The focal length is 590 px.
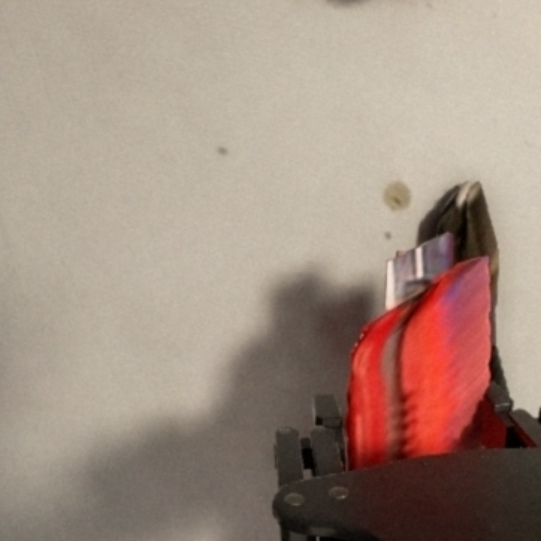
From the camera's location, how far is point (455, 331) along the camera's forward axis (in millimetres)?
172

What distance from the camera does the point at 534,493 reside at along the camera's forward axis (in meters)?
0.12

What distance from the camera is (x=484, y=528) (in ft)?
0.35

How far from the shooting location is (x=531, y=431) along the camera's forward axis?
15.7 centimetres

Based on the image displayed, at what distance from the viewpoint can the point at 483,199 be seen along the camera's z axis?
22.1 centimetres

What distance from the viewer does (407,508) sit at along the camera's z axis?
11.8cm

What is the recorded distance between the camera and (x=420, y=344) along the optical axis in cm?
16.8
